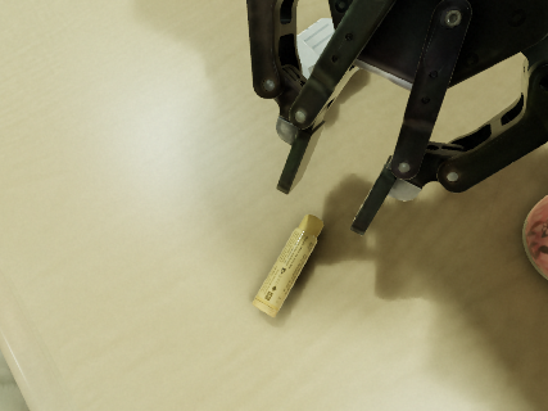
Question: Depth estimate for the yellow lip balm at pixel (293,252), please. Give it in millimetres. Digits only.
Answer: 219

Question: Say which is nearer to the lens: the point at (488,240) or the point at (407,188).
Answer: point at (407,188)

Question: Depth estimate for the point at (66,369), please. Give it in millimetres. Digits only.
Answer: 222

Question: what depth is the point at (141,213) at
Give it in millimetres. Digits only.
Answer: 248

